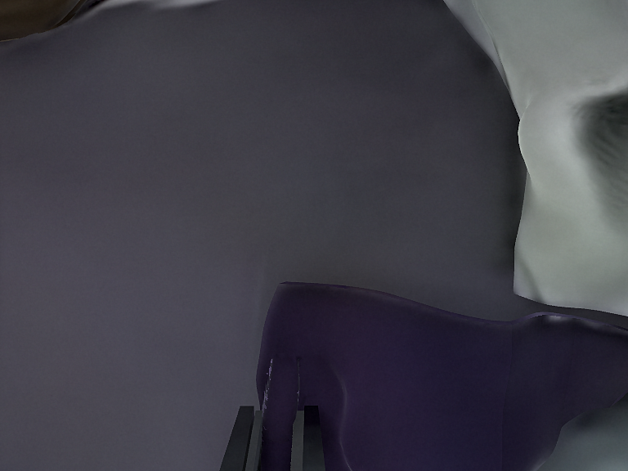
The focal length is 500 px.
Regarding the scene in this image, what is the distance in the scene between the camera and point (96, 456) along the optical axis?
20.4 cm

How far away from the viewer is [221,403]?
0.190 metres

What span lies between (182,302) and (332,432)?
72 millimetres

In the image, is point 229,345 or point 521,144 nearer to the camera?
point 521,144

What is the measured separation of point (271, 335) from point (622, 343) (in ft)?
0.367

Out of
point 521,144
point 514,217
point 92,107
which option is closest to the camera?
point 521,144

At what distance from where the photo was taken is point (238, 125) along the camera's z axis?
17.5cm

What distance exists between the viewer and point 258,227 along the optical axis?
17.5 centimetres

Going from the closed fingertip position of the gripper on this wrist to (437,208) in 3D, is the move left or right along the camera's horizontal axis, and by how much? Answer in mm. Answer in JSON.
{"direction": "right", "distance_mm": 50}

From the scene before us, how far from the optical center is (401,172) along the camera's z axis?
16.4cm

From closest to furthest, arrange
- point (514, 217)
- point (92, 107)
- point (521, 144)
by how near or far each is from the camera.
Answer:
1. point (521, 144)
2. point (514, 217)
3. point (92, 107)

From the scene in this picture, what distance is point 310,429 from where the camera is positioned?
139 mm

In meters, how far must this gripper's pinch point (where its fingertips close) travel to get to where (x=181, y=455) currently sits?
0.070

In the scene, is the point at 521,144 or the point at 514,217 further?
the point at 514,217

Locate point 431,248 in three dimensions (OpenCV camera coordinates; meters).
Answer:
(0.039, 0.004, 0.166)

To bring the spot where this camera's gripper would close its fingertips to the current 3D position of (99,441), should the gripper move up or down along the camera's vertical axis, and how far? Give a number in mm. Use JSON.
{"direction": "down", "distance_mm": 25}

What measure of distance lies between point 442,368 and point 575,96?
86mm

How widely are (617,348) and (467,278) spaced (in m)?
0.051

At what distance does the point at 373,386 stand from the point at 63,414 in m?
0.136

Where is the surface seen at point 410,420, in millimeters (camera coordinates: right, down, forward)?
(27, 51, 138)

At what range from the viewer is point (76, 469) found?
20.5 centimetres

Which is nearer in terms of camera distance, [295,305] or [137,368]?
[295,305]

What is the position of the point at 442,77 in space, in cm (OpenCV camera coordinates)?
(4.2, -5.1, 16.4)

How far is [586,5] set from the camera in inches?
6.19

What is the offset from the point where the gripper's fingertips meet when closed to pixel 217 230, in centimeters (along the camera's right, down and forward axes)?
(-2.4, -6.0, 2.7)

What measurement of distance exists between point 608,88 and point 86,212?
178 mm

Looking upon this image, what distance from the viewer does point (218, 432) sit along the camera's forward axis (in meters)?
0.193
